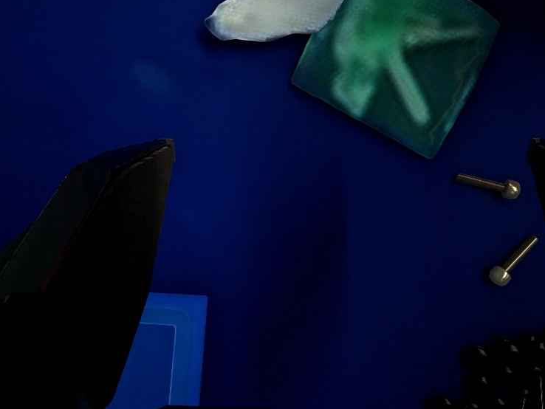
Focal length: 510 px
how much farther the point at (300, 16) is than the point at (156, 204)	2.6 in
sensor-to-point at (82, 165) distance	3.2 in
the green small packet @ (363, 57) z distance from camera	6.7 in
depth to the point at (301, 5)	6.4 in
